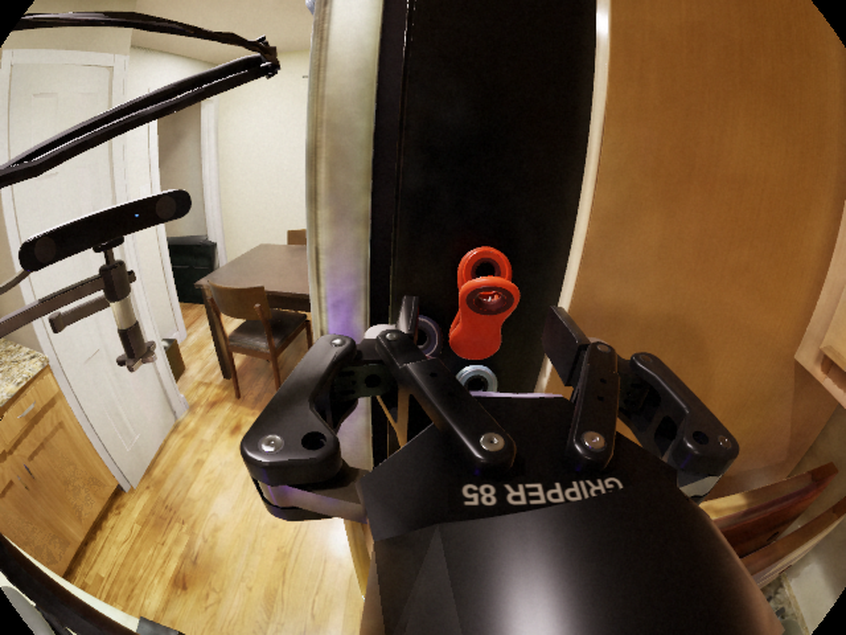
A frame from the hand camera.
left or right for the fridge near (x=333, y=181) Left.
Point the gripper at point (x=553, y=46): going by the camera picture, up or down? Up.
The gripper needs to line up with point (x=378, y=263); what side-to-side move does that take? 5.9 centimeters left.
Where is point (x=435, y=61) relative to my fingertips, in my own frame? 2.4 centimeters left; 13.1 centimeters up; 5.1 centimeters forward.
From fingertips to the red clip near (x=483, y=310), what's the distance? 2.2 centimeters.
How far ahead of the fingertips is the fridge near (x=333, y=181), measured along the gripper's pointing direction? 5.6 centimeters.
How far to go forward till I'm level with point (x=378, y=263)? 6.0 centimeters.
